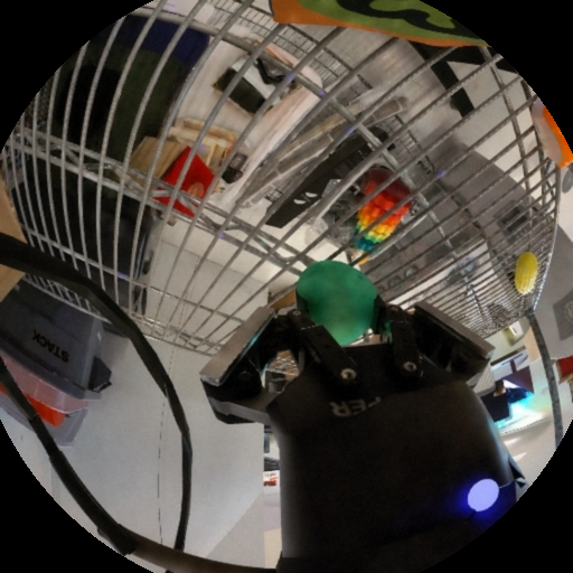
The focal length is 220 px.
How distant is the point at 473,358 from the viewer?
71 millimetres

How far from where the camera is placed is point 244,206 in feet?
2.308

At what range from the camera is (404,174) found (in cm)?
10.6

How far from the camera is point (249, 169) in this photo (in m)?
0.484

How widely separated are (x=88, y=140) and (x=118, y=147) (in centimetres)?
10.4

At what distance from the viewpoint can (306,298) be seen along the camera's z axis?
0.476 feet

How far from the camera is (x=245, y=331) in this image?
3.94 inches

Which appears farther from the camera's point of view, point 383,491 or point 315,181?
point 315,181

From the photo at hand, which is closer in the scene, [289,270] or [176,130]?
[289,270]

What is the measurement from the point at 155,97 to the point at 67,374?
0.581m

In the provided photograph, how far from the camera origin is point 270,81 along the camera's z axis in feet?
0.895

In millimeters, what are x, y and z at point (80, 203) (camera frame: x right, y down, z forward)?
(-160, -65, 105)

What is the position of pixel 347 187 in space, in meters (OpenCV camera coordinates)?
(0.177, -0.288, 0.571)

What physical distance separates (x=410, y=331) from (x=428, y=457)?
0.247ft

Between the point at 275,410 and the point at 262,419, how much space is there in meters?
0.011

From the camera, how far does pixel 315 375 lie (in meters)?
0.081

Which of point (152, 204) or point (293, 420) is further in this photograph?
point (152, 204)
